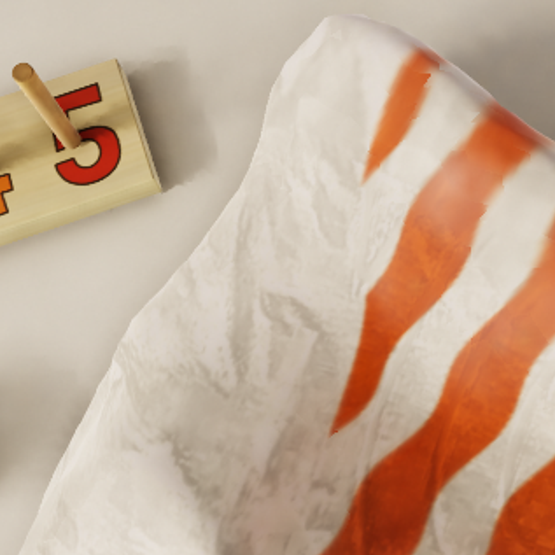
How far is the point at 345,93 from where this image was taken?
1.023 feet

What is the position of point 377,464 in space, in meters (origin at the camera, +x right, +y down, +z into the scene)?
(0.031, 0.059, 0.282)

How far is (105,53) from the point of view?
39.5 centimetres

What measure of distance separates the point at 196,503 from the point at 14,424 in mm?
122

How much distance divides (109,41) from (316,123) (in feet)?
0.400

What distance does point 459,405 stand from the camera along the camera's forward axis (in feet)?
0.938

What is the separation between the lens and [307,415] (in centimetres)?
28.5

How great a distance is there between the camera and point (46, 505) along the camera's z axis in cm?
30.0

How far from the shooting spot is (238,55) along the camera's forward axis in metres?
0.387

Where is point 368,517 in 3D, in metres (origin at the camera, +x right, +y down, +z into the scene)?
(0.028, 0.073, 0.272)

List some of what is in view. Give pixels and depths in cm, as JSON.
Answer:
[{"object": "wooden peg toy", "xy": [97, 146], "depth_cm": 36.7}]

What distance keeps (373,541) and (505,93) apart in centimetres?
19.2

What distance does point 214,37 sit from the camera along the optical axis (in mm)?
391

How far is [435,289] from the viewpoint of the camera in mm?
291

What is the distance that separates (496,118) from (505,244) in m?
0.038
